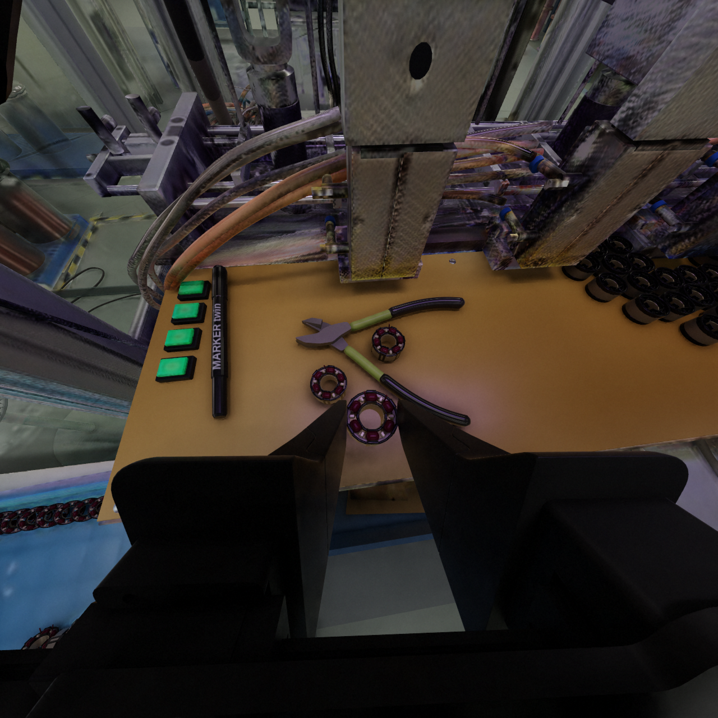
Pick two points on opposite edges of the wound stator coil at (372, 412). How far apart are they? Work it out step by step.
Real size ≈ 2.7 cm
Opposite edges: (372, 389), (372, 446)
Apparent size = 446 - 389 = 57 px
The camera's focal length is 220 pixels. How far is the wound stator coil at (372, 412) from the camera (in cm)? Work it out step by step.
Depth = focal length * real size / apparent size = 220 * 2.7 / 57 = 10.4 cm
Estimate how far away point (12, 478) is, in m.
0.321
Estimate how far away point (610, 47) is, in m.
0.131
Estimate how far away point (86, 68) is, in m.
0.282
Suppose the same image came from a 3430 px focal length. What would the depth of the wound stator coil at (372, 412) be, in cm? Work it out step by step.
Depth = focal length * real size / apparent size = 3430 * 2.7 / 57 = 162.5 cm
